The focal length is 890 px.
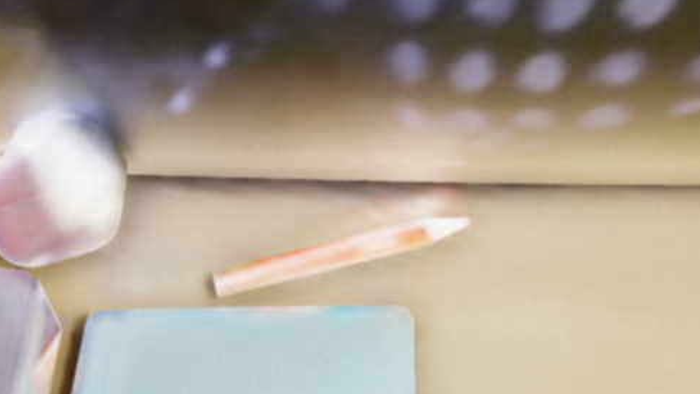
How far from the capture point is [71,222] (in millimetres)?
245

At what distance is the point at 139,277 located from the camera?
10.39 inches

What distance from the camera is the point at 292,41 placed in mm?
204

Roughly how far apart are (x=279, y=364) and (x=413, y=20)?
0.306 feet

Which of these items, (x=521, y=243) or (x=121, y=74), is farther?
(x=521, y=243)

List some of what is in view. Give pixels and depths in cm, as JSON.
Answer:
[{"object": "orange pencil", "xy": [272, 270], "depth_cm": 25.4}]

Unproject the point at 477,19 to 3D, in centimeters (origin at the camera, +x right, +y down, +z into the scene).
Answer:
(2.8, -3.9, 19.4)

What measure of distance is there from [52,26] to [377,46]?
7.5 cm

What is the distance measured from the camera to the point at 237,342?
0.760 ft

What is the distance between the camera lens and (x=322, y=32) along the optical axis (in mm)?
200

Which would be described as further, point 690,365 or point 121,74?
point 690,365

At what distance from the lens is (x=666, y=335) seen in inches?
10.01

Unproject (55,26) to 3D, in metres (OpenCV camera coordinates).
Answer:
(-0.068, -0.039, 0.202)

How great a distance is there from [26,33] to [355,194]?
0.11m

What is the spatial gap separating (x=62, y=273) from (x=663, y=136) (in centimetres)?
17.5

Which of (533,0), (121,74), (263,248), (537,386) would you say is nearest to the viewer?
(533,0)

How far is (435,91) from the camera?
223mm

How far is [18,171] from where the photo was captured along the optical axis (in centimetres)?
23.4
